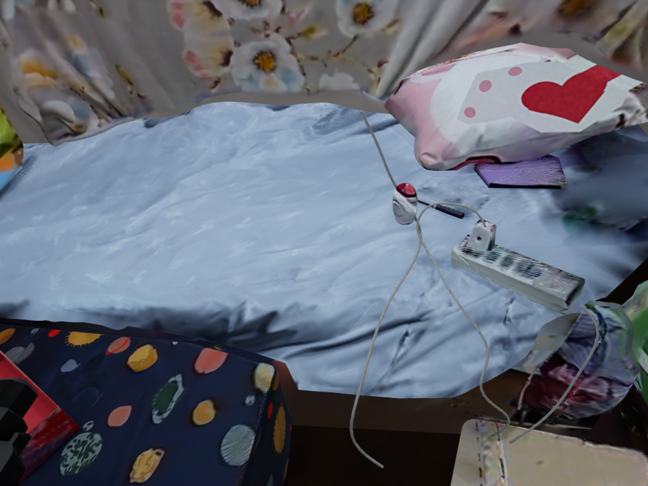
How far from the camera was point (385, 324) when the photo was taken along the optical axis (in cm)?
57.1

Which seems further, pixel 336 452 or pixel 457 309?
pixel 336 452

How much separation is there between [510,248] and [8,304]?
2.980 ft

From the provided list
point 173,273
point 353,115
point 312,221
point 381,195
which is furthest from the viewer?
point 353,115

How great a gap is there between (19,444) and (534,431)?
29.13 inches

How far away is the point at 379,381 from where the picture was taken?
0.533 metres

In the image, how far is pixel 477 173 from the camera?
0.824 meters

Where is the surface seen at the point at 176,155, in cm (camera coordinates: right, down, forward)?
(-41.7, -24.7, 107.1)

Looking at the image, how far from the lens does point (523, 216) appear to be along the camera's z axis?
699 millimetres

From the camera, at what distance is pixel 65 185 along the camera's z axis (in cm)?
101.6

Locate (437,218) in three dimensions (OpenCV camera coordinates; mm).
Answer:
(219, -47, 730)

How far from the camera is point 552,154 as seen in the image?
33.36 inches

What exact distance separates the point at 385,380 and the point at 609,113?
2.342ft

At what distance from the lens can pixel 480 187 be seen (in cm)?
79.4

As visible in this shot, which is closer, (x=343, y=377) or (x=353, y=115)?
(x=343, y=377)

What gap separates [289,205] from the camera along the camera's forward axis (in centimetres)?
81.8

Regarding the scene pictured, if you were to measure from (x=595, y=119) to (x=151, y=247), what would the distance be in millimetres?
937

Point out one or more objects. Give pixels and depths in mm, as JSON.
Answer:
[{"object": "pink pillow", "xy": [548, 107], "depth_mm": 783}]
